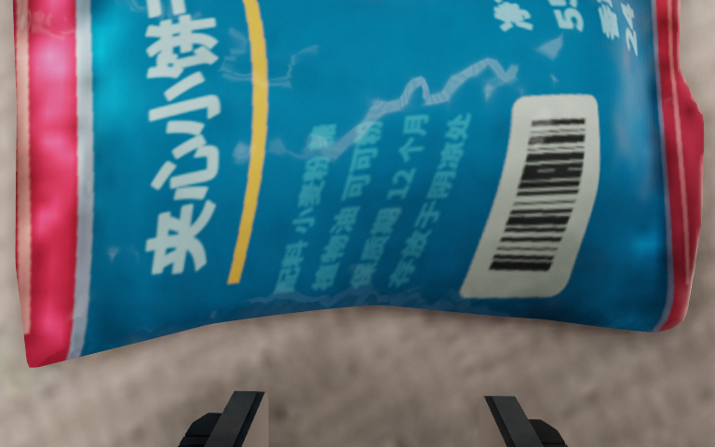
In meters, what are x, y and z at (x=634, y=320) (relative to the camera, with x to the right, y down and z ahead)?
(0.073, 0.026, 0.185)

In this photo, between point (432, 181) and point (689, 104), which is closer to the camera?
point (432, 181)

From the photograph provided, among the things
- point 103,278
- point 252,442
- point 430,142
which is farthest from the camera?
point 103,278

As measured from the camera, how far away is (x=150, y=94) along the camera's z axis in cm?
17.7

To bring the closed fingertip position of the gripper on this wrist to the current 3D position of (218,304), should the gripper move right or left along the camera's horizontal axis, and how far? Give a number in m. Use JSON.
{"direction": "left", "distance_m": 0.040}

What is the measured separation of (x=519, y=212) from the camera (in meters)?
0.17

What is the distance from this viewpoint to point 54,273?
185 millimetres

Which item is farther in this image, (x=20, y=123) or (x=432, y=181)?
(x=20, y=123)

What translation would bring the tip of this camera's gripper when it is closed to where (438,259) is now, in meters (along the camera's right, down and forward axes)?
(0.017, -0.038, 0.027)

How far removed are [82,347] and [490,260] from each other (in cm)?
10.9

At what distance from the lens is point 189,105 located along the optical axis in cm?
17.3

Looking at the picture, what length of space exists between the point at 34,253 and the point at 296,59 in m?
0.09

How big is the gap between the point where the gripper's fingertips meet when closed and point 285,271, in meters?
0.05

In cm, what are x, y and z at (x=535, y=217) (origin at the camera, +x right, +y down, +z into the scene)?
(4.3, -0.1, 16.9)

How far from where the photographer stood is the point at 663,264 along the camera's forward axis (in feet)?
0.60

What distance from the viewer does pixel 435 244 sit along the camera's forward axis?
0.17m

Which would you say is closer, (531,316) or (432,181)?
(432,181)

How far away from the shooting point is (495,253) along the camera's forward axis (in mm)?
174

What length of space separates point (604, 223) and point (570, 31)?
4.7 cm

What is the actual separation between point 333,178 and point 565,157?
0.179ft

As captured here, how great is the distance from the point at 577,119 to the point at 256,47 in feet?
0.26

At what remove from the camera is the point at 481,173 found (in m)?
0.16

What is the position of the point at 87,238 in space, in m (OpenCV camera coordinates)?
(-0.071, 0.004, 0.183)

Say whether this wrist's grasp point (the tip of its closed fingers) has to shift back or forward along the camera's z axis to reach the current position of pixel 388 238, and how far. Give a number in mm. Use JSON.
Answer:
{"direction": "forward", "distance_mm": 24}

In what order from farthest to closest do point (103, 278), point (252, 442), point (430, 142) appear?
point (103, 278), point (430, 142), point (252, 442)

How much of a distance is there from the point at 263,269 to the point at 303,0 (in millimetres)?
68

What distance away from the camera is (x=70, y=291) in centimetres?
18.4
